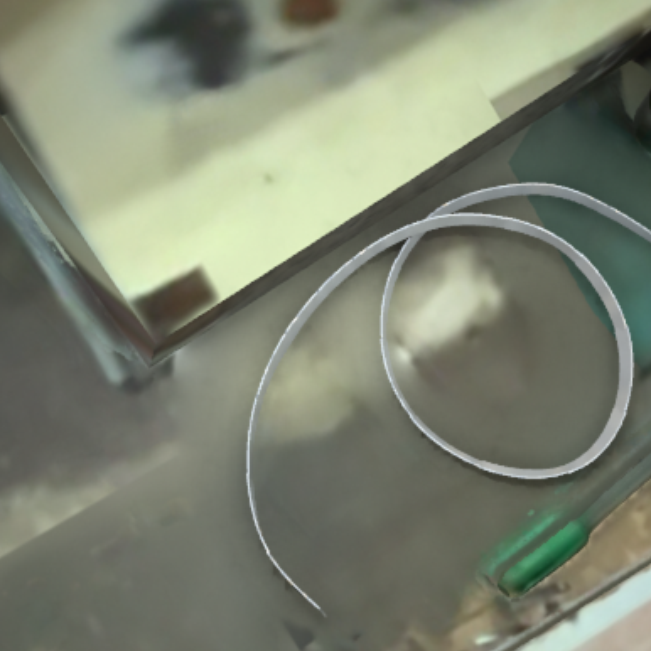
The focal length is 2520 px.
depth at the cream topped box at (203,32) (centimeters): 106.1
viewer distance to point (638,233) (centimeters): 111.5
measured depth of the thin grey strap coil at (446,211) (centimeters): 110.3
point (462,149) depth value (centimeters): 108.2
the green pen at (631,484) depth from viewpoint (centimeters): 107.4
